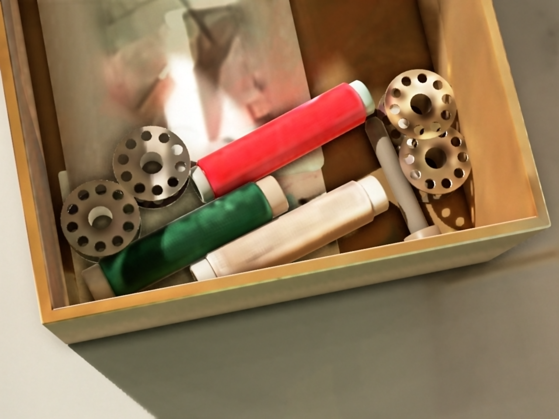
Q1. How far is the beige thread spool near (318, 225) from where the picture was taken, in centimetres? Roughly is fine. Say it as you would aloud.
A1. twenty-eight centimetres

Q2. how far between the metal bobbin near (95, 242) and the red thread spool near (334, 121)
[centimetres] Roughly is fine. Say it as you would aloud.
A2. seven centimetres

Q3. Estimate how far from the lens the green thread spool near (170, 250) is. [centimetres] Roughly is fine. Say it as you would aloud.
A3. twenty-eight centimetres

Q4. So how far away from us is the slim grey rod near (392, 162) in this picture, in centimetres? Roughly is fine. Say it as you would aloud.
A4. twenty-nine centimetres

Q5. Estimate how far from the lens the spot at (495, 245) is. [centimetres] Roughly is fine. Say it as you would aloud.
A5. twenty-six centimetres

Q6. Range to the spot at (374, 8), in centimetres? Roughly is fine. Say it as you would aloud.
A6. thirty-one centimetres

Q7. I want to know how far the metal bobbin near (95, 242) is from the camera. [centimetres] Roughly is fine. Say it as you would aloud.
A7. twenty-seven centimetres

